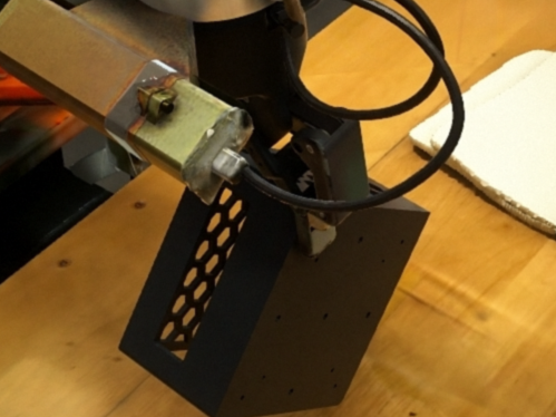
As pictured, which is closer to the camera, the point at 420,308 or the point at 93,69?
the point at 93,69

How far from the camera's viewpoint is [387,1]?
1259 mm

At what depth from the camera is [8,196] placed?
1.331 m

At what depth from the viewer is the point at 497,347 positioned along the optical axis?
93.4 cm

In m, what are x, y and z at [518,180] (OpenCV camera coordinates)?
(0.181, -0.021, 1.040)

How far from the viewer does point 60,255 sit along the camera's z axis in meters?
1.008

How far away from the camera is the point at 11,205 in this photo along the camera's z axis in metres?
1.321

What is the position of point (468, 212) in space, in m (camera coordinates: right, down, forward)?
(0.143, 0.003, 1.038)

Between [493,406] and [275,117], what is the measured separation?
1.059 feet

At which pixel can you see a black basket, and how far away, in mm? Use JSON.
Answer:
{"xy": [282, 310], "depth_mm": 749}

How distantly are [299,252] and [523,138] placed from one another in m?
0.396

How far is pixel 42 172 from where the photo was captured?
1.359m

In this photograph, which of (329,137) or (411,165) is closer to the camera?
(329,137)

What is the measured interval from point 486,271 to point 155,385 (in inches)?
9.98

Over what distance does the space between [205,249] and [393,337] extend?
0.526ft

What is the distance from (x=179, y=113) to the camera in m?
0.565

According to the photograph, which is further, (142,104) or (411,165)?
(411,165)

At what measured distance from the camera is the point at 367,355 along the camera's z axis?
3.051 feet
